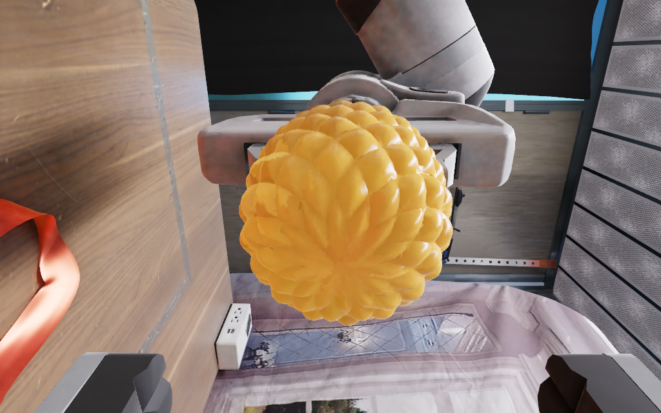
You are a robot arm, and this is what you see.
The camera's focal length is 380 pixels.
Is the target, the point at 17,76, left or right of where the fingers are? -> Left.
Is the target, the red ribbon near 61,271, left or right of where the fingers are? -> Left.
Is the target, the point at 412,241, left or right of where the fingers are? -> Right.
Is the target, the point at 398,104, left or right of where the fingers are? -> Right.
pointing line of jaws within 1 cm of the yellow bumpy ornament near 330,169
True or false? -> False.
Give me the range from the camera to the red ribbon near 61,271. [centimetres] -> 34.4 cm.
how far is the yellow bumpy ornament near 330,169 in front of gripper along the direction its pointing
[centimetres] -> 5.4 cm.
What depth would a depth sensor at the camera report for the point at 17,76, in centimetres? -> 30.8 cm.
